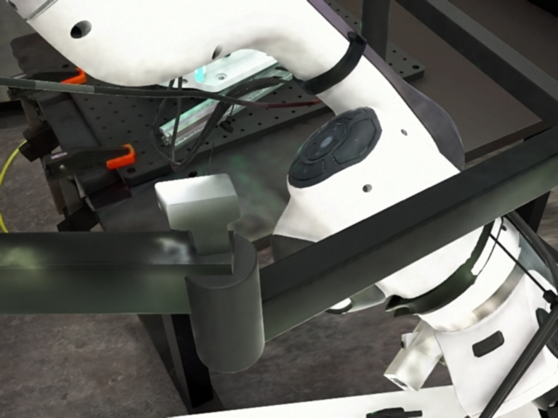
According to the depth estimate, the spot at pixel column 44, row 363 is 1.603 m from the camera.
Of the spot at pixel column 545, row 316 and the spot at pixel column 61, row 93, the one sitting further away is the spot at pixel column 61, row 93.
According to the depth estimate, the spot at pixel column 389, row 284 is 0.426 m from the camera.
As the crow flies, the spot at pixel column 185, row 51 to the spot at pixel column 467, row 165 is 1.810 m.
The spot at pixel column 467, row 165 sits 2.082 m from the camera.
